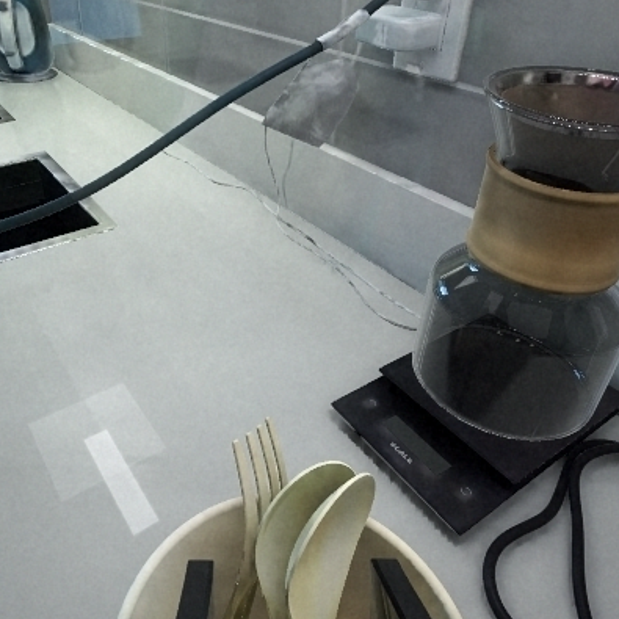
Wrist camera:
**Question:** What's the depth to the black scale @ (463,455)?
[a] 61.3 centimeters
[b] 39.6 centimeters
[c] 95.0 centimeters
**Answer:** [b]

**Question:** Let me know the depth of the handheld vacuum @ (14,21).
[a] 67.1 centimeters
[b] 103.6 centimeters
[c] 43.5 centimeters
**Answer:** [b]

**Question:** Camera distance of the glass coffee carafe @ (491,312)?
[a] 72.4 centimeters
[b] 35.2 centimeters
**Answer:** [b]

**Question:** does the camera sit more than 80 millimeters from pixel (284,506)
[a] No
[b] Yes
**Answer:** [b]

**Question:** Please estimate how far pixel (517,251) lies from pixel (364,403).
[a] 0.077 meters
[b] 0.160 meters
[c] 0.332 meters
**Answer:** [b]

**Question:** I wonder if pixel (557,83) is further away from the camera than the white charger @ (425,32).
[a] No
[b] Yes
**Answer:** [a]

